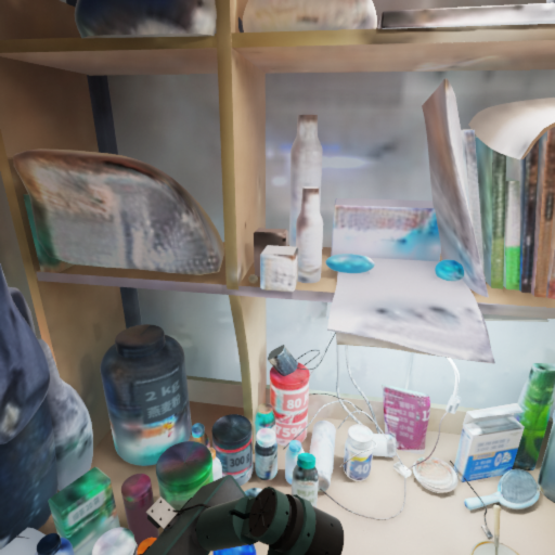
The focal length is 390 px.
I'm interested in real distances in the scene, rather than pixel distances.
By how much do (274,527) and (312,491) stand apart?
38.4 cm

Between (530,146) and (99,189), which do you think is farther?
(99,189)

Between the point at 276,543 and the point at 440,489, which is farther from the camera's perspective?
the point at 440,489

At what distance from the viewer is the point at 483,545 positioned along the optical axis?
643 millimetres

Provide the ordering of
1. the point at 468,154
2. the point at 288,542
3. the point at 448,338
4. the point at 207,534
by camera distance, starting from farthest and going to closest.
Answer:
the point at 468,154 → the point at 448,338 → the point at 207,534 → the point at 288,542

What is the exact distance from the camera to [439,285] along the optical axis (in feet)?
2.041

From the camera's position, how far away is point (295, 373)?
2.933 feet

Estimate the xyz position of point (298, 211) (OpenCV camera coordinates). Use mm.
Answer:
(39, -120, 708)

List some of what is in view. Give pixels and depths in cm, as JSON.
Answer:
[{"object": "reading material", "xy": [442, 118], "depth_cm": 55.4}, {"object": "magazine", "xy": [383, 315], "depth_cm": 54.8}, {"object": "white box", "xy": [279, 259], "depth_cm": 60.2}, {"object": "large black tub", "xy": [139, 431], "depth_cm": 82.9}]

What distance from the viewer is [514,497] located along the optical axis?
76.8 centimetres

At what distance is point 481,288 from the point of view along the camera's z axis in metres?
0.601

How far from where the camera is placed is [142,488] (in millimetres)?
651

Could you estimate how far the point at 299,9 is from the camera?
1.659 ft

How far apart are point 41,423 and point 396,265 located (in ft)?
2.233

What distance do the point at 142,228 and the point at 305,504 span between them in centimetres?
45.9

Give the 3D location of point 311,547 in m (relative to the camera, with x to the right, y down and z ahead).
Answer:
(0.036, 0.283, 0.406)

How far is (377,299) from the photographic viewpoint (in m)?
0.577

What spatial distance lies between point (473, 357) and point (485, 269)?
21.7 cm
